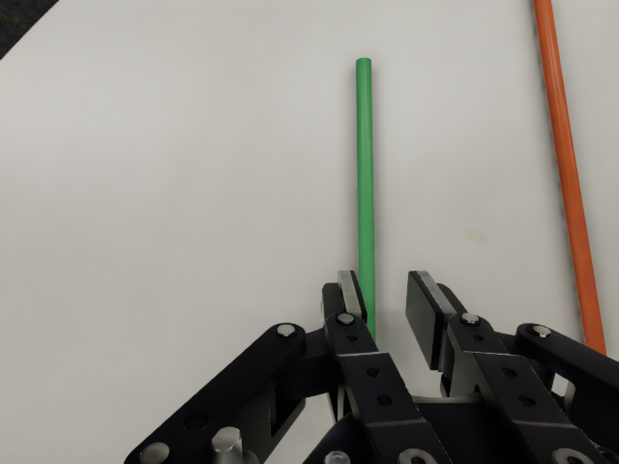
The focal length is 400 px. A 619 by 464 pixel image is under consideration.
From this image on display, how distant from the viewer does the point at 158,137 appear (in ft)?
0.675

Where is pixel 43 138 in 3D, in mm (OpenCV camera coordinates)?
(-136, -48, 205)

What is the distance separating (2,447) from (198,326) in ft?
0.350

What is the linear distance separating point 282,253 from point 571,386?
12.8cm

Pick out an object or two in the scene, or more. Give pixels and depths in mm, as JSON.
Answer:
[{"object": "green straw", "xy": [362, 168], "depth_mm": 198}, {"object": "orange straw", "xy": [558, 113], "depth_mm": 202}]

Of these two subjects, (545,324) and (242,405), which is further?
(545,324)

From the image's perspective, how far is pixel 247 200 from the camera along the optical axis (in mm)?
203

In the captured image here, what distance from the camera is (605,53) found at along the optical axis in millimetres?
214

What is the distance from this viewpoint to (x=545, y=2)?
208mm

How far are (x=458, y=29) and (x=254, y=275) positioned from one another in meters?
0.169

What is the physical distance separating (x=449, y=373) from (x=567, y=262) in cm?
11.9

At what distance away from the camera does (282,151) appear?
206 millimetres

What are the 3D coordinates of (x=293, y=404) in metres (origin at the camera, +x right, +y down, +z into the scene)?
(-0.005, 0.050, 0.117)

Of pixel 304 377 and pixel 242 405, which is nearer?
pixel 242 405

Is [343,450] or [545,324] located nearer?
[343,450]

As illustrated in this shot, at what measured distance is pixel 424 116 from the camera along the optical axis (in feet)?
0.685

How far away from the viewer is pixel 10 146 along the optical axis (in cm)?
20.4

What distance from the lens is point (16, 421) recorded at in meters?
0.190
